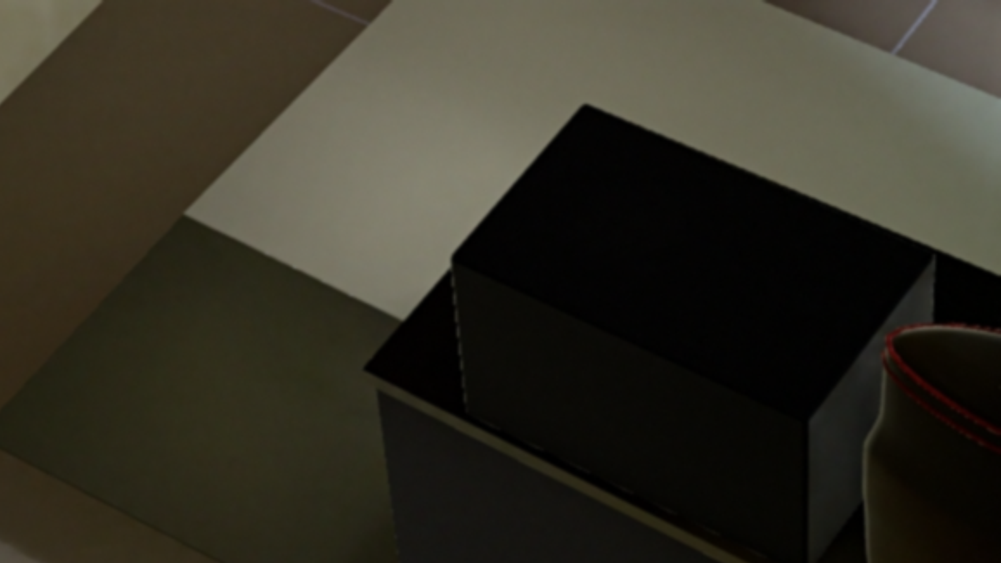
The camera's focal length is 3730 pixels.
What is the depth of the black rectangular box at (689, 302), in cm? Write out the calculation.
True size ≈ 40.1 cm
Edge pixels: (611, 483), (746, 173)
Size in the image = sqrt((746 - 611)^2 + (483 - 173)^2) = 338 px
Depth = focal length * true size / size in the image = 3730 * 40.1 / 338 = 442.5 cm
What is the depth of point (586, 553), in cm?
459.4
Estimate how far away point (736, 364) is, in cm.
417.2
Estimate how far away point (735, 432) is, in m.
4.209
